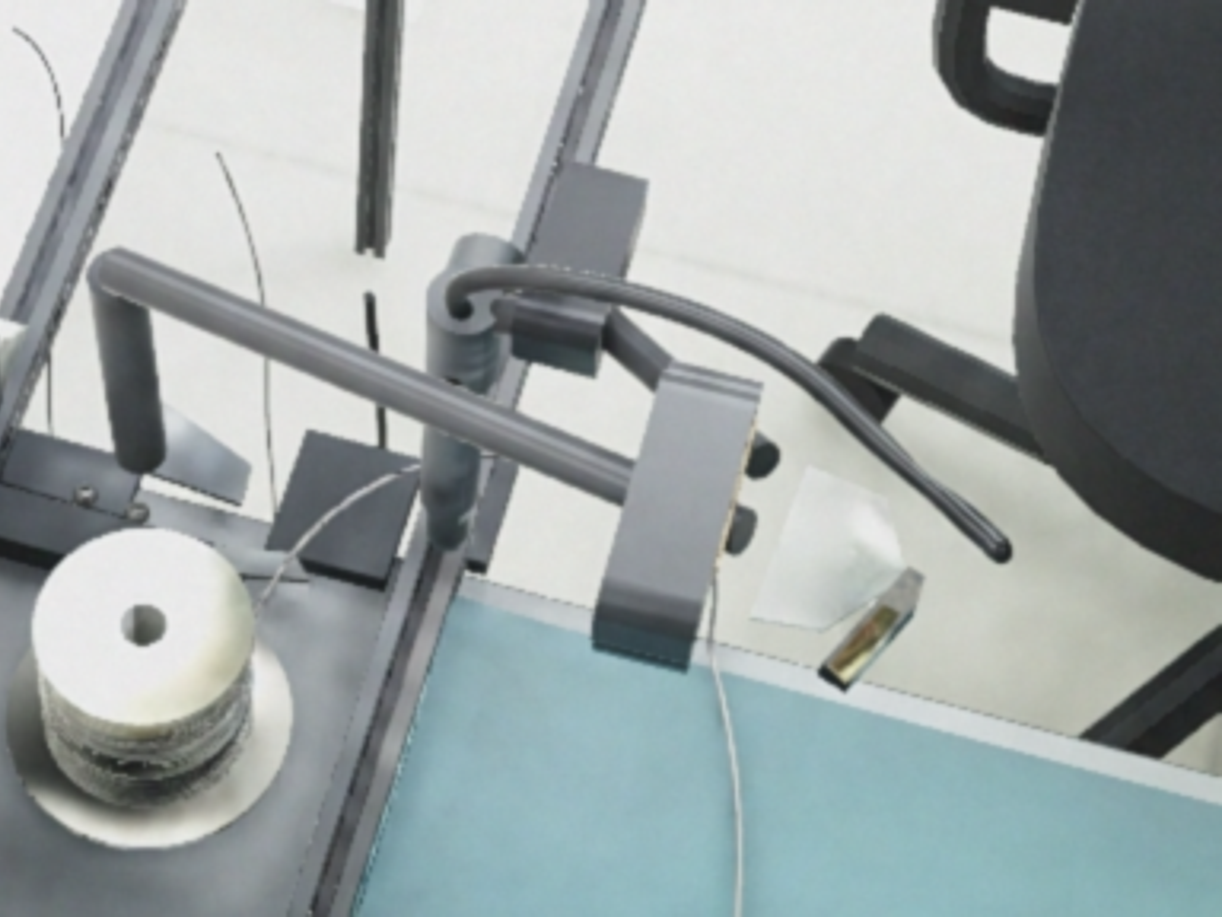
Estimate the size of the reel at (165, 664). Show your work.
True size: about 10.8 cm
Edge pixels: (107, 846), (204, 544)
Size in pixels = sqrt((204 - 107)^2 + (846 - 544)^2) = 317 px
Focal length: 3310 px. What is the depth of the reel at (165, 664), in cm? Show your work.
Depth = focal length * true size / size in pixels = 3310 * 10.8 / 317 = 112.8 cm
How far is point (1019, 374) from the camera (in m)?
1.578
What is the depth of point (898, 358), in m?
1.989
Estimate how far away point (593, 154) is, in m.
1.242
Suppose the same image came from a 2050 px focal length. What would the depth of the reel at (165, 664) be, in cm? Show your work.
Depth = focal length * true size / size in pixels = 2050 * 10.8 / 317 = 69.8 cm
